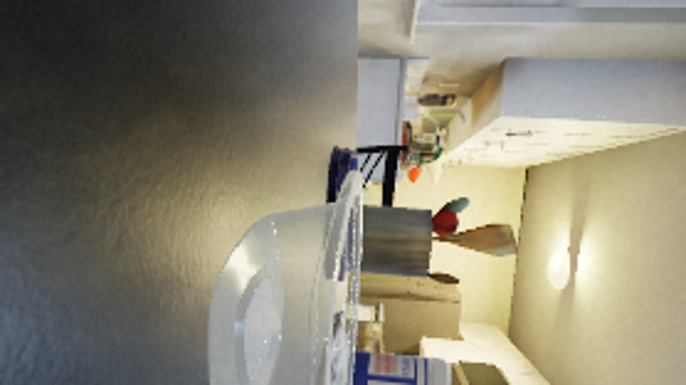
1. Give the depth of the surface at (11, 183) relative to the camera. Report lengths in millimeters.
76 mm
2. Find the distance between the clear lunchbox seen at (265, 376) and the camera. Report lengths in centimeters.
15.0 cm
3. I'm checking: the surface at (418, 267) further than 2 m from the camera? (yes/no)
no
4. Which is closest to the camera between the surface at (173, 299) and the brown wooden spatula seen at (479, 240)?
the surface at (173, 299)
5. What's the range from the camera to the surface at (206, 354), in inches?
6.3 in
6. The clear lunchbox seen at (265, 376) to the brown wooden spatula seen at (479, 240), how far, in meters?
0.616 m
